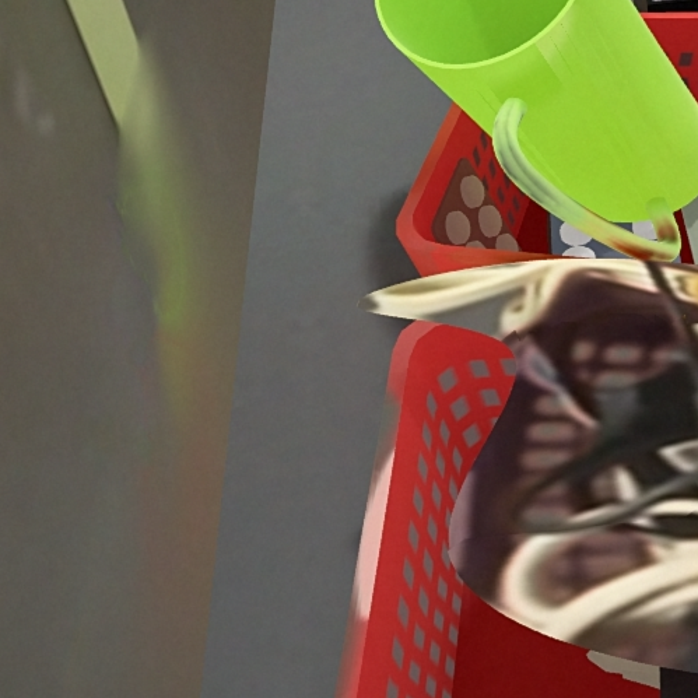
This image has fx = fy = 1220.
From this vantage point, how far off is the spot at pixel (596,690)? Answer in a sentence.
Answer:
It's about 0.288 meters away.
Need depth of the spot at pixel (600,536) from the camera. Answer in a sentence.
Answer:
The camera is 0.253 meters from the spot at pixel (600,536).
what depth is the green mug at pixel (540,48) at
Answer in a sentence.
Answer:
That's 0.281 meters.
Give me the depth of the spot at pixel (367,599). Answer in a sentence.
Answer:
The camera is 0.264 meters from the spot at pixel (367,599).
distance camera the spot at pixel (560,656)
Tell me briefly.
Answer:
Depth: 0.295 meters.
